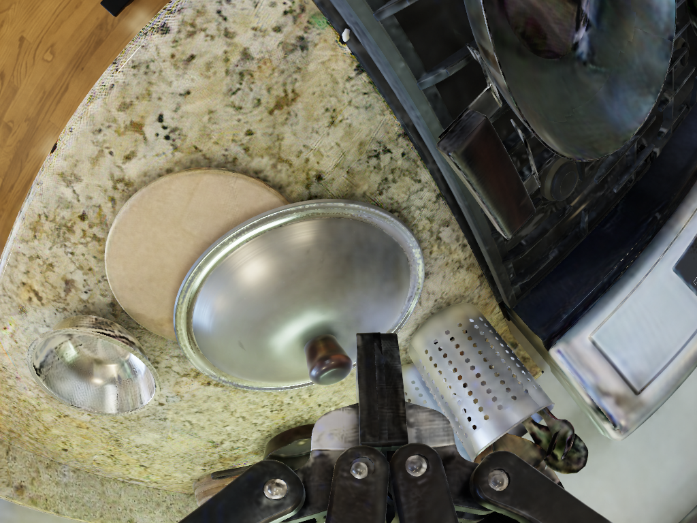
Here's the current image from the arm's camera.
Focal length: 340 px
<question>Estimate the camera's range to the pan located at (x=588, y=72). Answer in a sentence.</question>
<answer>Seen from the camera, the pan located at (x=588, y=72) lies at a depth of 22.3cm.</answer>
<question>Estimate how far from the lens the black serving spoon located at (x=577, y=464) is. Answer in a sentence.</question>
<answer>The z-distance from the camera to the black serving spoon located at (x=577, y=464) is 27.5cm.</answer>
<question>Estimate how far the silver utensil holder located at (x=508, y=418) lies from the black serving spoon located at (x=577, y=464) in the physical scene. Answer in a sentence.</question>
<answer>The estimated distance from the silver utensil holder located at (x=508, y=418) to the black serving spoon located at (x=577, y=464) is 12.0cm.</answer>
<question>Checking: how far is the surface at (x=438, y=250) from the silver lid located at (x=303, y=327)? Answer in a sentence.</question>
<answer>The distance separating the surface at (x=438, y=250) and the silver lid located at (x=303, y=327) is roughly 16.9cm.</answer>
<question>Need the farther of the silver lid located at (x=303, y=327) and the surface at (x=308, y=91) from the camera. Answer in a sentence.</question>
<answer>Comparing the silver lid located at (x=303, y=327) with the surface at (x=308, y=91), the object at greater depth is the silver lid located at (x=303, y=327).</answer>
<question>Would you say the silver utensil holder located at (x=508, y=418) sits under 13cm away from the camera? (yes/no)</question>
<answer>No.</answer>
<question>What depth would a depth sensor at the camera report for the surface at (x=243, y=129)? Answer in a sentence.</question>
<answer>The estimated depth of the surface at (x=243, y=129) from the camera is 21.5cm.</answer>
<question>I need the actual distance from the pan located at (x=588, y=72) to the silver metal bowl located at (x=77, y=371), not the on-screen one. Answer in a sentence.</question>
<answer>The pan located at (x=588, y=72) and the silver metal bowl located at (x=77, y=371) are 58.9cm apart.</answer>
